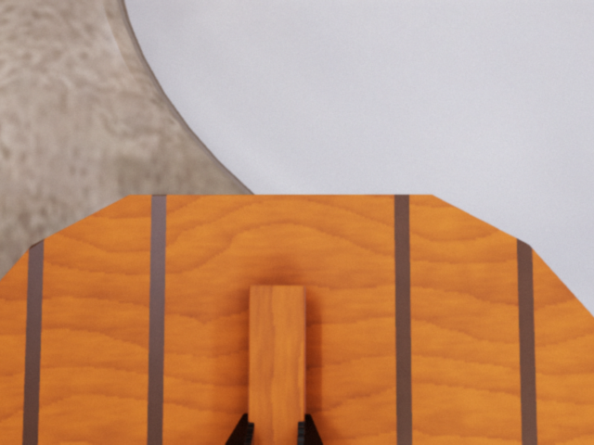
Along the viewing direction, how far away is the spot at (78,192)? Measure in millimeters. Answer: 269
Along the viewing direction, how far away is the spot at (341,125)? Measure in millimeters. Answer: 401
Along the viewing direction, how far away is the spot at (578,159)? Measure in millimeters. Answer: 416
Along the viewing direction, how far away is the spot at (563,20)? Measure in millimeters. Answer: 441
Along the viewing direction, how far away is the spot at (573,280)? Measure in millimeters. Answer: 353
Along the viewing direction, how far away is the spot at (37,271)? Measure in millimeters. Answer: 151
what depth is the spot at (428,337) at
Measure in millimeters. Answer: 148
